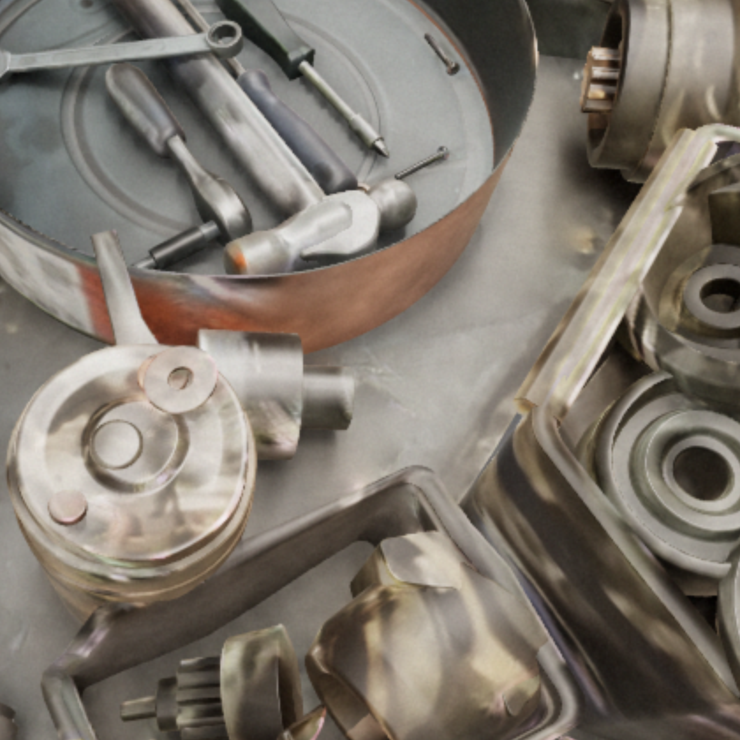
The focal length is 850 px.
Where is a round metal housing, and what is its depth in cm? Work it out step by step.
Location: (178, 495)
Edges: (9, 495), (216, 365)
Size in pixels = √((216 − 9)² + (495 − 365)²) = 244 px
Actual size ≈ 7.6 cm
Distance = focal length × actual size / size in pixels = 850 × 7.6 / 244 = 26.5 cm
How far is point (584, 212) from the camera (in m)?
0.47
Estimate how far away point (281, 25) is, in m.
0.49
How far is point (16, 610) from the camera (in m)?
0.35
